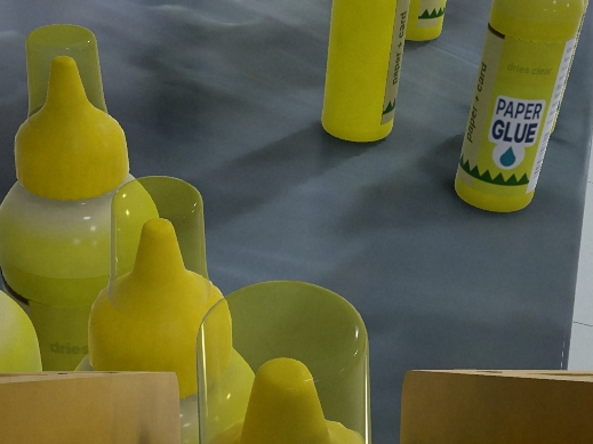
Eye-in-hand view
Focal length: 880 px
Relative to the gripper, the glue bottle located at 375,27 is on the right.
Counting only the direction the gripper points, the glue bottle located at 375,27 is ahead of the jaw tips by 30.0 centimeters.
